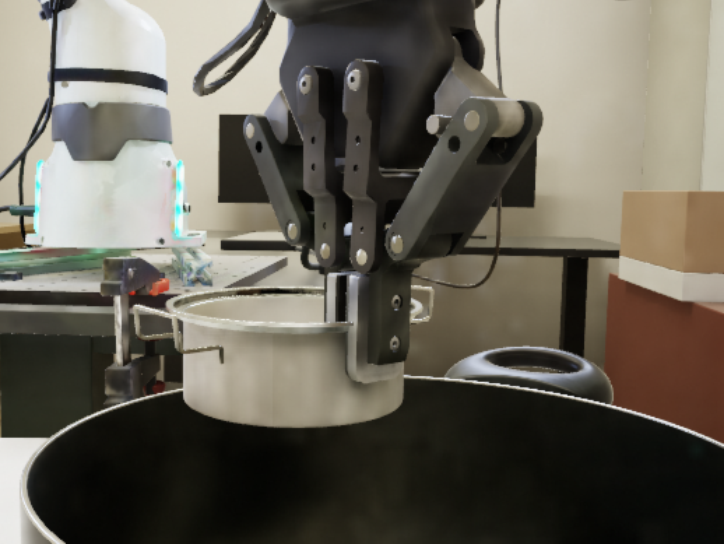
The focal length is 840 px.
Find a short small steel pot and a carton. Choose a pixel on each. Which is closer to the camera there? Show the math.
Short small steel pot: at (225, 368), depth ≈ 29.8 cm
Carton: at (672, 239), depth ≈ 181.2 cm
Depths: 29.8 < 181.2
Closer: short small steel pot
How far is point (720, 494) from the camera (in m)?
0.299
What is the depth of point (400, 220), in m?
0.263
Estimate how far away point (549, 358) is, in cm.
43.7
